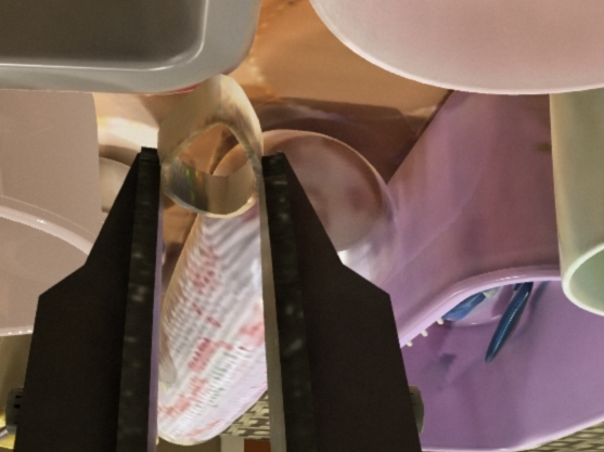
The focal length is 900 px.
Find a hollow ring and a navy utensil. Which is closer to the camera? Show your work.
Hollow ring: at (204, 107), depth ≈ 11.9 cm
Navy utensil: at (521, 300), depth ≈ 46.1 cm
Depths: 11.9 < 46.1
Closer: hollow ring
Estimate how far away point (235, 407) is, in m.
0.459
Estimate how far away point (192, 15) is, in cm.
21.4
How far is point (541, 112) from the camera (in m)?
0.297
